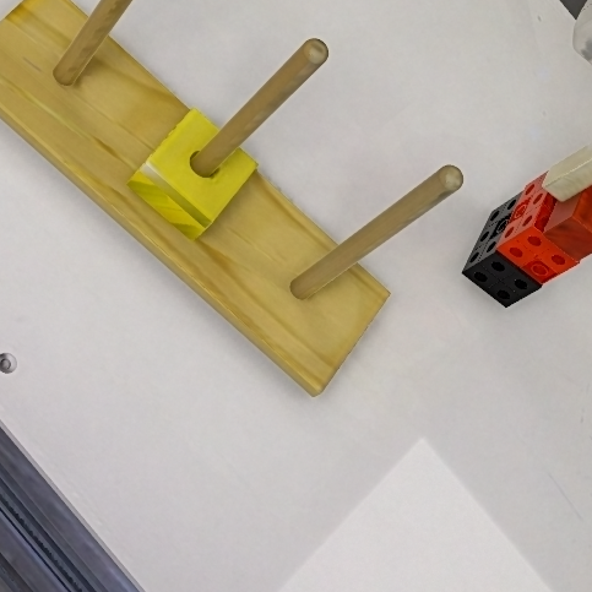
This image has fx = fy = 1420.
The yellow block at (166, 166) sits 30.9 inches from the camera.
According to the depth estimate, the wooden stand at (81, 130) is 31.7 inches from the camera.
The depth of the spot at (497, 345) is 36.1 inches.
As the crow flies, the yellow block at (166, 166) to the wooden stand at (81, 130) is 2.2 inches.
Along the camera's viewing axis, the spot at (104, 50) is 32.7 inches out.
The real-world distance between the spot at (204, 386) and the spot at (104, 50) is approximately 8.1 inches.
